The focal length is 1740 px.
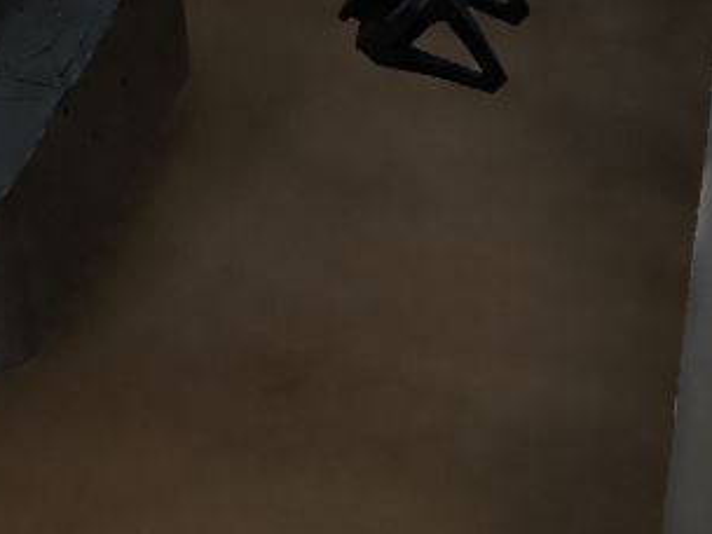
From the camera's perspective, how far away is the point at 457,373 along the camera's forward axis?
5.181ft

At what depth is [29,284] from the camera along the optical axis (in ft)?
4.855

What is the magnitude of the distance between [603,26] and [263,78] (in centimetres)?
38.5

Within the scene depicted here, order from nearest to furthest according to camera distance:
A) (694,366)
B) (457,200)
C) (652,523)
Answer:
(694,366) < (652,523) < (457,200)

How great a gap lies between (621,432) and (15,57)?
626 mm

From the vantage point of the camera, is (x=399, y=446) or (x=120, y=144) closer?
(x=399, y=446)

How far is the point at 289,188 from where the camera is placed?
69.65 inches

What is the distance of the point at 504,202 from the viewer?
1.744 m

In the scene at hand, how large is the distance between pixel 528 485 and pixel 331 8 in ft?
2.372

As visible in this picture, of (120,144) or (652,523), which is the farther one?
(120,144)

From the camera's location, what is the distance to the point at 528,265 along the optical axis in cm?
167.8

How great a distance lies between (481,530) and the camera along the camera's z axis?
57.17 inches

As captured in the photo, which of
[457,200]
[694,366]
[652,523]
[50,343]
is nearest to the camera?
[694,366]

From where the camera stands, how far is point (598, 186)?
1.758 m

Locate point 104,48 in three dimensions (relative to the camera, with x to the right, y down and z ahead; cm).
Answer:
(-22.8, -19.8, 156.3)

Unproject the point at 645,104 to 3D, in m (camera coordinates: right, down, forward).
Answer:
(0.305, -0.172, 1.850)

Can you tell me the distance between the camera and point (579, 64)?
6.244 ft

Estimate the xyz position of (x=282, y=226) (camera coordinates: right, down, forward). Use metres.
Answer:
(-0.073, -0.041, 1.729)

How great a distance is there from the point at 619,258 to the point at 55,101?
56.3cm

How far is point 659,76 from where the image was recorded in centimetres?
188.4

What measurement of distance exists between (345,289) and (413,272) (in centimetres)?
6.8

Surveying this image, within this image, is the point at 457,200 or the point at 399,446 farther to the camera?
the point at 457,200

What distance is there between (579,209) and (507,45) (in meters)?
0.279
